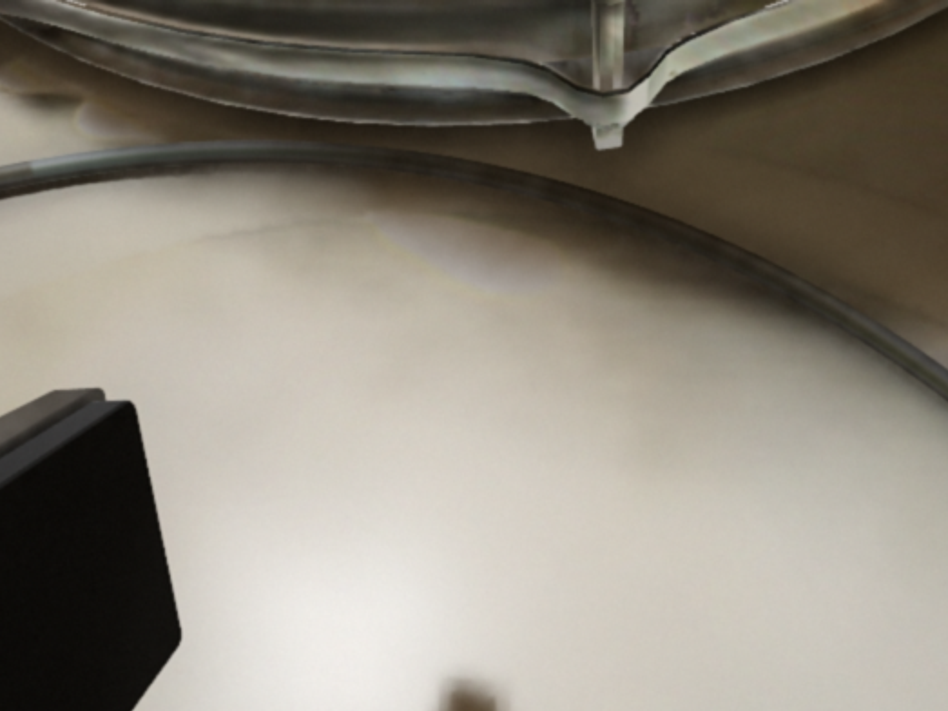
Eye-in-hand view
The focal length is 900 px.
the spot at pixel [256, 80] up/down from approach axis (gripper frame) = Up: 38 millimeters
left or right from the jaws to the spot at pixel [666, 298] = Right
end effector approach offset of the spot at pixel [666, 298] = 91 millimeters
claw tip to the spot at pixel [397, 379] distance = 89 millimeters
